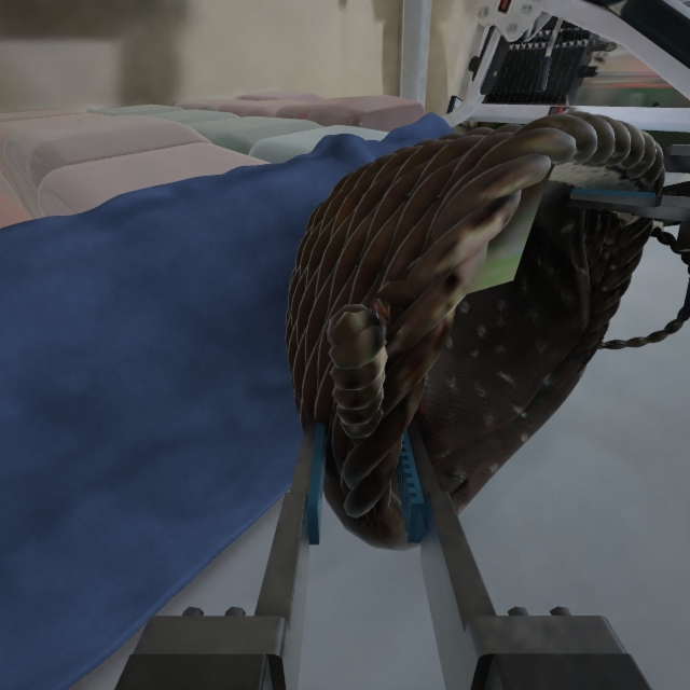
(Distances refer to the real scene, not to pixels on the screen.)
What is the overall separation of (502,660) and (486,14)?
153.2cm

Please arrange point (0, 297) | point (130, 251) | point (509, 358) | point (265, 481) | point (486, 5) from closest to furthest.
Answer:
1. point (0, 297)
2. point (130, 251)
3. point (265, 481)
4. point (509, 358)
5. point (486, 5)

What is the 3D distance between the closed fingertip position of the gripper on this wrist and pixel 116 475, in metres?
0.143

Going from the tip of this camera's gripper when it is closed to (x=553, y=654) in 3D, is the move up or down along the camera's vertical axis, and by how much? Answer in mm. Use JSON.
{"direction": "down", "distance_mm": 19}

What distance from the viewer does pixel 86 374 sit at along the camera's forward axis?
0.170 meters

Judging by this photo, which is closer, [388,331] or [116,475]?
[388,331]

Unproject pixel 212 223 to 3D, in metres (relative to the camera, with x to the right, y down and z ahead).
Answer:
(-0.073, -0.067, 0.205)

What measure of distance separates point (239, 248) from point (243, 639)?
7.21 inches

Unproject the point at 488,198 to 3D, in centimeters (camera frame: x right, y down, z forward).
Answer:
(4.1, -4.1, 10.5)

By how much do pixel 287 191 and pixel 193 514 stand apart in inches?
8.78

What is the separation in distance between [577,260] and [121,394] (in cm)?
33.3

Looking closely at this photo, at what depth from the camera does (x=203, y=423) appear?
226mm

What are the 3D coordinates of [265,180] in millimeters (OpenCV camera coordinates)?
(-53, -111, 250)

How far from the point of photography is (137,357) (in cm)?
18.1

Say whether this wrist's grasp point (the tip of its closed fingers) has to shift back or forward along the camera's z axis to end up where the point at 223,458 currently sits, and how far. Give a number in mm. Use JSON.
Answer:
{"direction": "forward", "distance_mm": 95}

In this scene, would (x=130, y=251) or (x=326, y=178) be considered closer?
(x=130, y=251)

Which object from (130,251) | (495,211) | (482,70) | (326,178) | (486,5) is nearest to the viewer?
(495,211)

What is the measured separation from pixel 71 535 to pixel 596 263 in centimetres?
40.5

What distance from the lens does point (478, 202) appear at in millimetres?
104

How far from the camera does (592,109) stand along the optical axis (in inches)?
54.26

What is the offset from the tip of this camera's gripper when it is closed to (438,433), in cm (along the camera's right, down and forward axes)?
(6.0, 3.0, 11.3)

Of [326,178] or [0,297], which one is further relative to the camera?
[326,178]

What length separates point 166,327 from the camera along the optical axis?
18.7 centimetres

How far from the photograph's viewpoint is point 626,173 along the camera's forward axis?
0.222 m

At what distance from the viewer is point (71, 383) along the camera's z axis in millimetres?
166

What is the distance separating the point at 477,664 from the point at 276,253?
204mm

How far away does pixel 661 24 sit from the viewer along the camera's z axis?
80.6 centimetres
